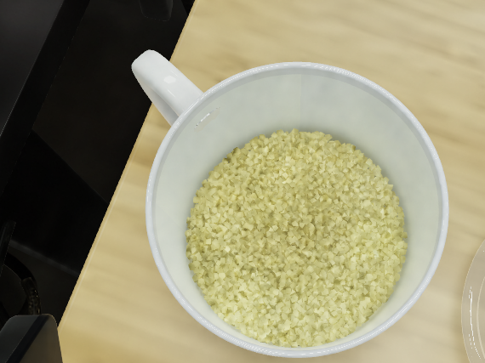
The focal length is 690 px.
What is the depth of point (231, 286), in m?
0.20
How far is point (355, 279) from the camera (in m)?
0.20
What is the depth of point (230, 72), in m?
0.26
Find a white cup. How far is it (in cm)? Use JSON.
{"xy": [330, 94], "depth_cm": 18.3}
